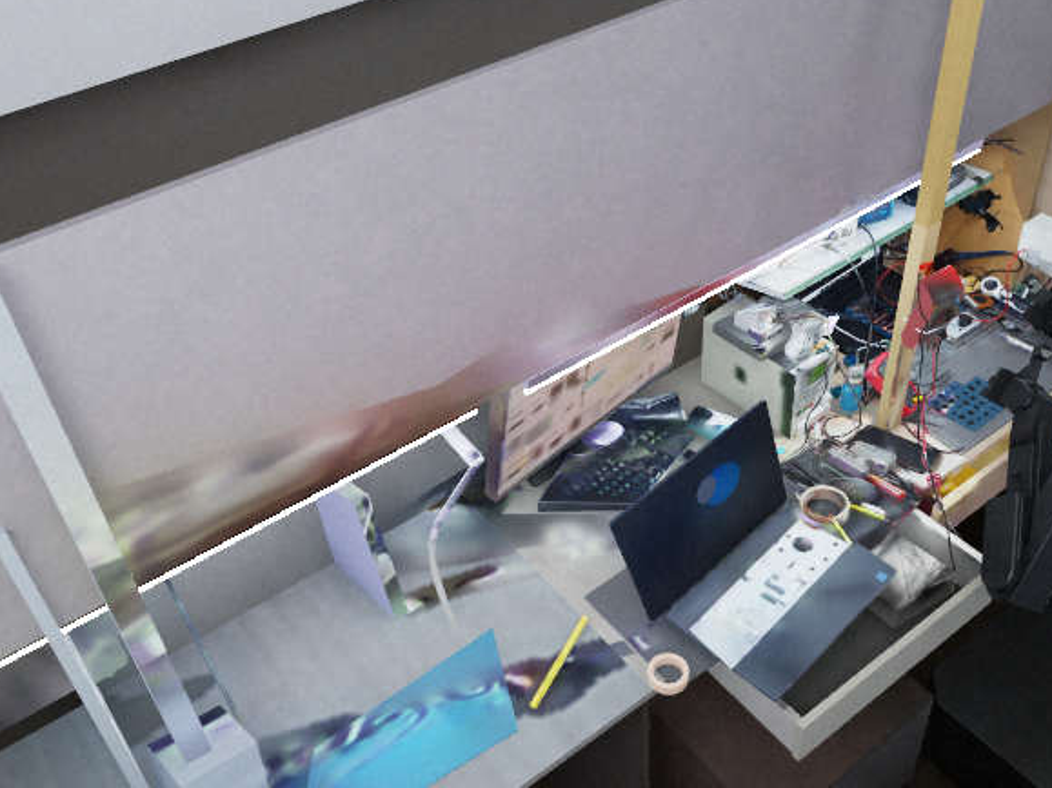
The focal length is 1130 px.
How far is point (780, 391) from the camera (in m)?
2.332
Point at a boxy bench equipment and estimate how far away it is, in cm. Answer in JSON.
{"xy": [802, 336], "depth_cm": 229.4}
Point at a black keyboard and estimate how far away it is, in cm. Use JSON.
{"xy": [629, 462], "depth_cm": 232.6}
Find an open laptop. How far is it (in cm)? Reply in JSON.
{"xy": [762, 591], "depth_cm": 205.8}
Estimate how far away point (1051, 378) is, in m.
2.496
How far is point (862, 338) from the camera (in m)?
2.615
